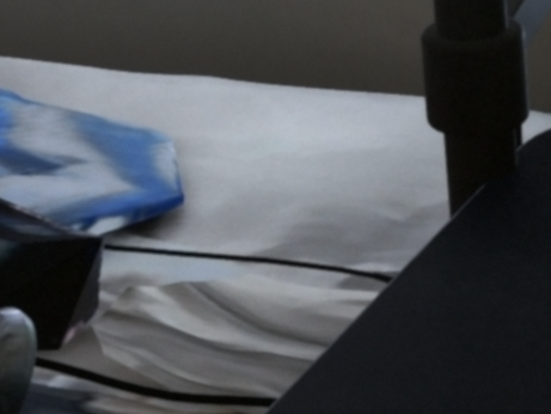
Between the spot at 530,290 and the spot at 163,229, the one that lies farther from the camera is the spot at 163,229.
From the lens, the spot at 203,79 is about 3.12 meters away.
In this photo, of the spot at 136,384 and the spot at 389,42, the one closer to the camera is the spot at 136,384.
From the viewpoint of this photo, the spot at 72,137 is 2.97 meters away.
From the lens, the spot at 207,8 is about 3.26 meters away.
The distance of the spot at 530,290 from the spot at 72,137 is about 1.18 meters.
